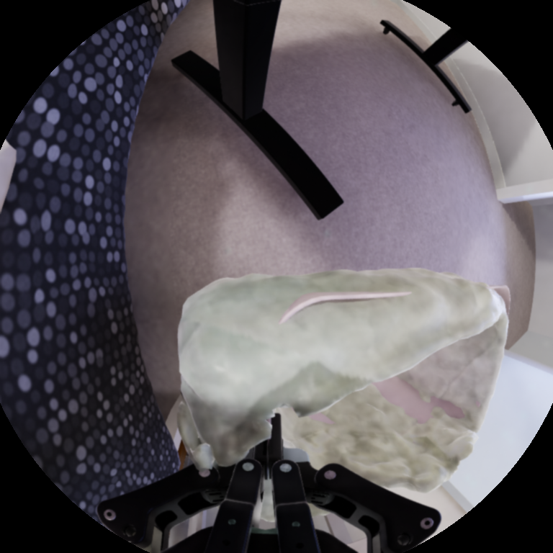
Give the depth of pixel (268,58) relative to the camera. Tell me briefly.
Depth: 0.201 metres.

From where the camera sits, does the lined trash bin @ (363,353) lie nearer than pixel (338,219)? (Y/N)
Y.

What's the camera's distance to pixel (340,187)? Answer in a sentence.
The depth is 0.484 metres.

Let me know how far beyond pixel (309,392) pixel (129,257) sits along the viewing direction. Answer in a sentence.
It's 0.358 metres farther away.

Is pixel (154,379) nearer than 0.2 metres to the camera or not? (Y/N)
N.

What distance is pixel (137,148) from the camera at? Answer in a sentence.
Pixel (137,148) sits about 0.398 metres away.

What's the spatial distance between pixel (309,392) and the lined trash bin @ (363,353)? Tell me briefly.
Around 0.027 metres, point to point.

